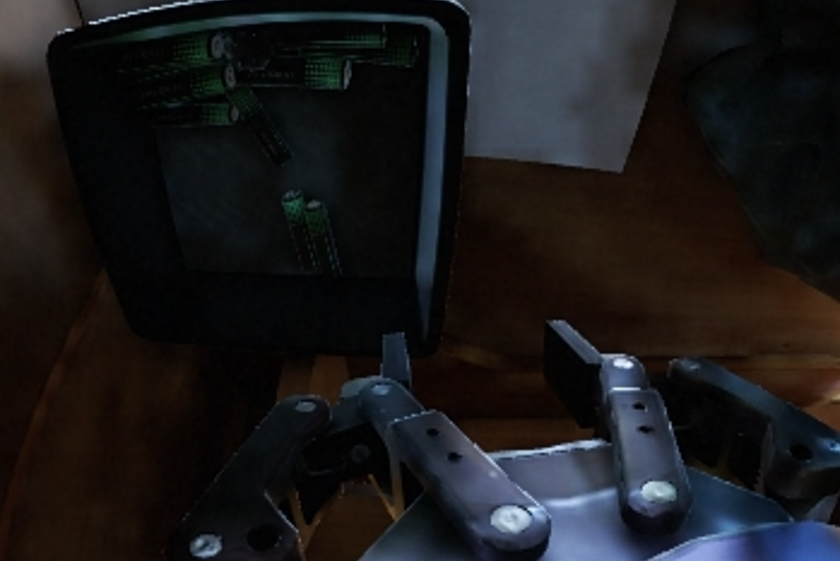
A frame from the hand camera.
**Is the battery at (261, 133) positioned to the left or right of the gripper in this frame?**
The lateral correction needed for the battery at (261, 133) is to the left.

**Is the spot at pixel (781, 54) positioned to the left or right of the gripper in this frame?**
The lateral correction needed for the spot at pixel (781, 54) is to the right.

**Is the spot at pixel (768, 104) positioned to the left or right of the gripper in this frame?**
The lateral correction needed for the spot at pixel (768, 104) is to the right.

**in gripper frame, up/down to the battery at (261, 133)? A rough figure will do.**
Looking through the wrist camera, the vertical separation between the gripper's forward line and the battery at (261, 133) is 0.08 m up.

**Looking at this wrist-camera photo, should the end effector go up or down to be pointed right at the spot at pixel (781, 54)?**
From the wrist cam's viewpoint, getting the tool on the spot at pixel (781, 54) means going up.

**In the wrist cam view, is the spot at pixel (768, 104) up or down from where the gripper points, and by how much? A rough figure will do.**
Seen from the wrist camera, the spot at pixel (768, 104) sits off the gripper axis vertically, at 0.10 m up.

